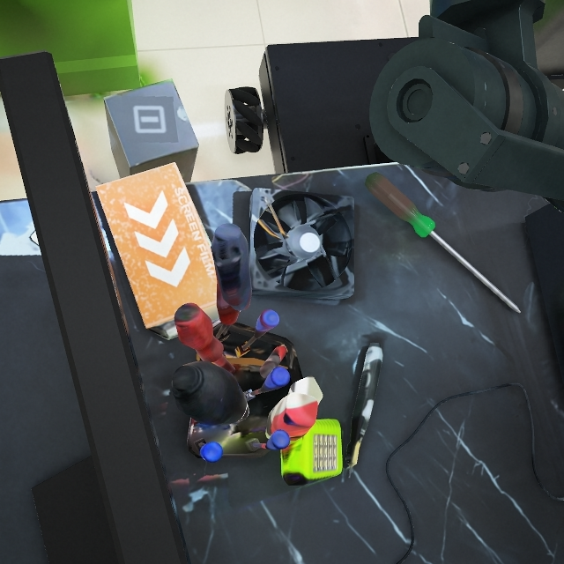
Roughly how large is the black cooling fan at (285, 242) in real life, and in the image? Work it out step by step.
Actual size: about 12.8 cm
Endpoints: (248, 241), (354, 245)
Apparent size = sqrt((354 - 248)^2 + (245 - 241)^2) = 106 px
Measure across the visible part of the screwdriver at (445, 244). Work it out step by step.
Actual size: about 25.5 cm
Endpoints: (367, 175), (520, 311)
Apparent size = sqrt((520 - 367)^2 + (311 - 175)^2) = 205 px
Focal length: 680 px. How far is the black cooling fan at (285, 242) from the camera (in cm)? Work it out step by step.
Depth = focal length * actual size / apparent size = 680 * 12.8 / 106 = 82.1 cm
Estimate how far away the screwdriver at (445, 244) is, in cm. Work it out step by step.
Depth = focal length * actual size / apparent size = 680 * 25.5 / 205 = 84.6 cm
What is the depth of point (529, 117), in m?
0.333
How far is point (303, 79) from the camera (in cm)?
154.2
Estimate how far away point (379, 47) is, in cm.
159.5
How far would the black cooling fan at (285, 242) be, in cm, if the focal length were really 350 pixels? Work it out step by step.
Depth = focal length * actual size / apparent size = 350 * 12.8 / 106 = 42.3 cm
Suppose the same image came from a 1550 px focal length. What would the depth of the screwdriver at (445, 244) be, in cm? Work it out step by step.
Depth = focal length * actual size / apparent size = 1550 * 25.5 / 205 = 192.8 cm
